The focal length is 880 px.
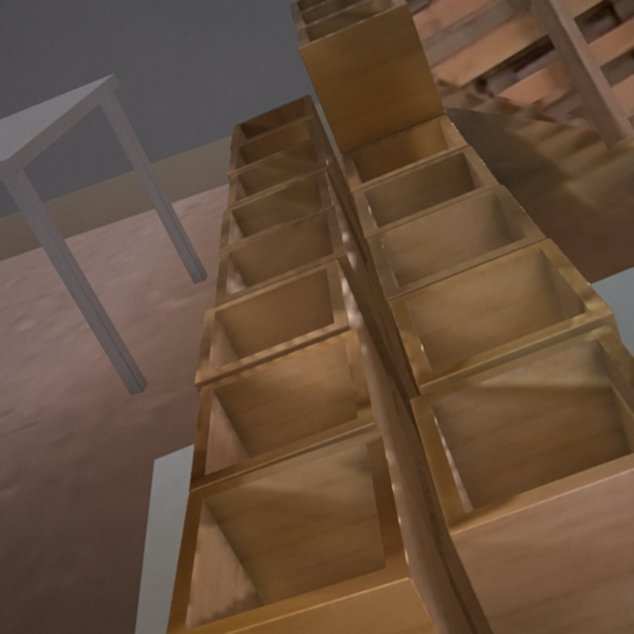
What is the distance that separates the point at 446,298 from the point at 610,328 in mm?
103

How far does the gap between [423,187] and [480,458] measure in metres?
0.271

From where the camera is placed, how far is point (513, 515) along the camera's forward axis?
293 mm

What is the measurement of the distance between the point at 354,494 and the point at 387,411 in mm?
74

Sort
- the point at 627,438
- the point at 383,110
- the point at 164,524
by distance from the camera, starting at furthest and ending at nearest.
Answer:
1. the point at 164,524
2. the point at 383,110
3. the point at 627,438

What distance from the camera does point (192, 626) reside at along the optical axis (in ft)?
1.026

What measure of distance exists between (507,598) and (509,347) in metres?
0.107

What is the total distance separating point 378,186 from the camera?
23.75 inches

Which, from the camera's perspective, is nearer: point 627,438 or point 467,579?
point 627,438

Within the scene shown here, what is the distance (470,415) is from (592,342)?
5.8 cm

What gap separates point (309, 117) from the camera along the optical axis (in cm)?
83.4

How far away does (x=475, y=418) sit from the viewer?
37.0cm

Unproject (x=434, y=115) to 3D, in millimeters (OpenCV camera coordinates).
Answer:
(91, -156, 683)

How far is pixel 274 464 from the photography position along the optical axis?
37.4 cm

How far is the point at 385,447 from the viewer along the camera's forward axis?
1.150 feet

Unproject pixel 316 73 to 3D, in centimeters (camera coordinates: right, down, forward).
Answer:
(0.0, -18.4, 66.5)

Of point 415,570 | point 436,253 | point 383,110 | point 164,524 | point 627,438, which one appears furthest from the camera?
point 164,524

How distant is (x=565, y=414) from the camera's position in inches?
14.63

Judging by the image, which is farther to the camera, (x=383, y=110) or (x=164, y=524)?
(x=164, y=524)

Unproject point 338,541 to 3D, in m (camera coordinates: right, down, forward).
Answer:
(0.009, 0.097, 0.381)

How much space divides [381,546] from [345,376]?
0.097 m

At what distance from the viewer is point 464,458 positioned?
379 millimetres

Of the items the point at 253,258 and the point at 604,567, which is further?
the point at 253,258
